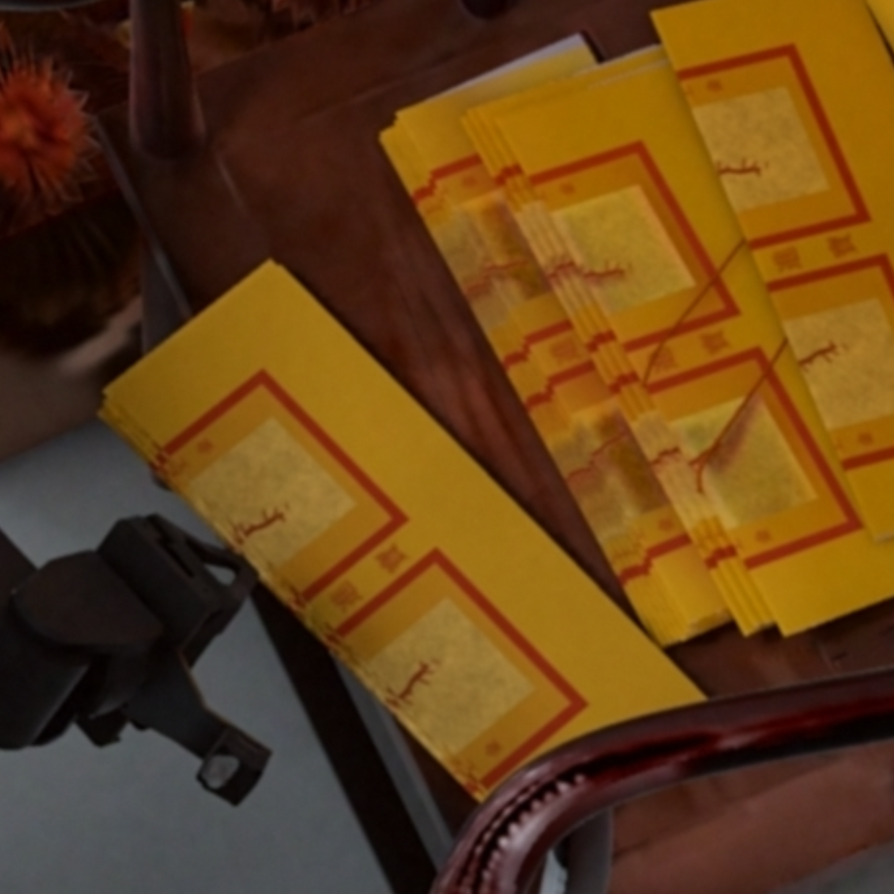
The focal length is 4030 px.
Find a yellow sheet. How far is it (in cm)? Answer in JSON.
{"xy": [272, 441], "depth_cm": 212.9}
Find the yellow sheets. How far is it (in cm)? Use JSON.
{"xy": [798, 563], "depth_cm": 209.4}
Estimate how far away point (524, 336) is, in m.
2.15
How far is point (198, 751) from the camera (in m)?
1.94
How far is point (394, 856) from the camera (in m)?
2.45
